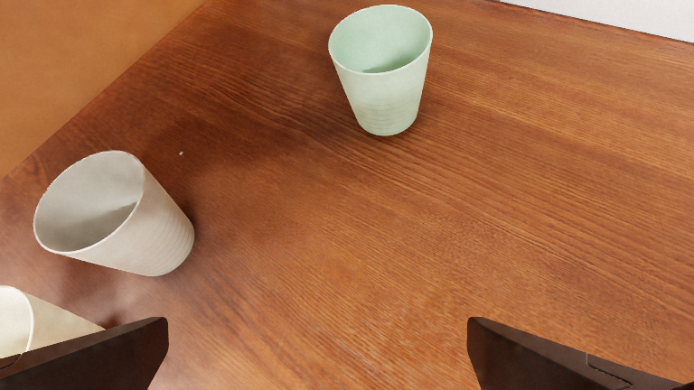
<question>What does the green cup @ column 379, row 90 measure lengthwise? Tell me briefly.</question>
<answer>Around 0.100 m, longest side.</answer>
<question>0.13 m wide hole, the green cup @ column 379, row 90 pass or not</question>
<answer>yes</answer>
